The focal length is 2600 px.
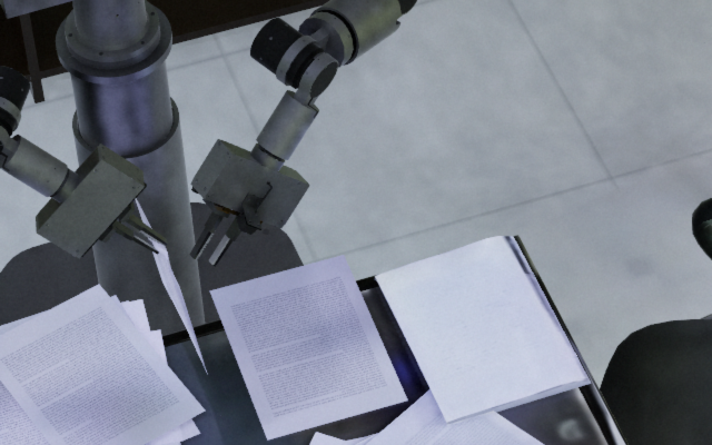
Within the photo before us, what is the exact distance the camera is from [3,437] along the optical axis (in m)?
3.680

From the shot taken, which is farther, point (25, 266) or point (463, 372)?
point (25, 266)

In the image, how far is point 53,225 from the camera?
353.2 cm

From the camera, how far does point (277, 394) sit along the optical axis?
3723mm

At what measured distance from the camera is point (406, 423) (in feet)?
12.051

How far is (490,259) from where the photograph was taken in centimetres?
385.6

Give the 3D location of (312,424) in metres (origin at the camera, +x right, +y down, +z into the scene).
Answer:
(-0.062, 0.286, 3.684)

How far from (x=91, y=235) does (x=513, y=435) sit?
25.79 inches

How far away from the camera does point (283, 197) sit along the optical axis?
11.583 feet

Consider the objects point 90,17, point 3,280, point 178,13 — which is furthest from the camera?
point 178,13

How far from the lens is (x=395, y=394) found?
12.189 feet

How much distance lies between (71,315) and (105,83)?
0.371 meters

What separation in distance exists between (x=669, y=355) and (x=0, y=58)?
171.8cm

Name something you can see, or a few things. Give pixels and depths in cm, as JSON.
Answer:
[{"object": "white printed sheet", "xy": [176, 294], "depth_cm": 367.7}]

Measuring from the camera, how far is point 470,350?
3745 mm

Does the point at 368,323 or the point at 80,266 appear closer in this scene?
the point at 368,323

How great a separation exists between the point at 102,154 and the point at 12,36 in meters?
1.783

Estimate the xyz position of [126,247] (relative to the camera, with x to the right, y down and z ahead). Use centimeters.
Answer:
(-34.8, 3.8, 393.9)
